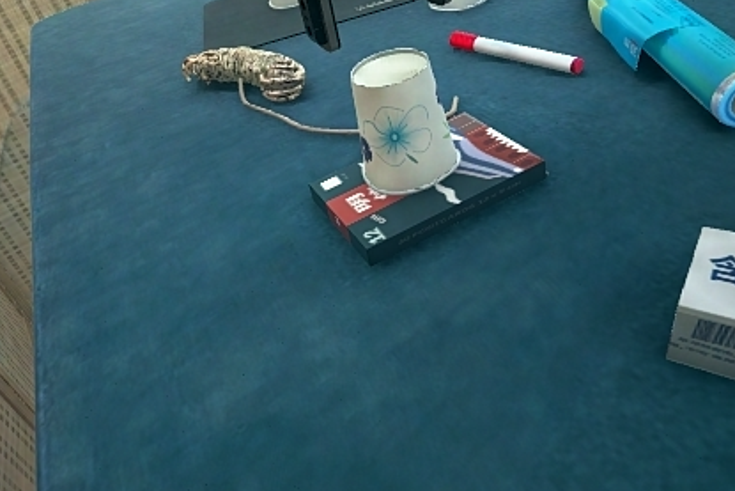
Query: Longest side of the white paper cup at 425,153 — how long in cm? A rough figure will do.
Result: 10 cm
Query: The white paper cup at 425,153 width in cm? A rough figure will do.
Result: 6 cm
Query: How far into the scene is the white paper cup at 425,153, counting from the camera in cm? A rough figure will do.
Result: 41 cm
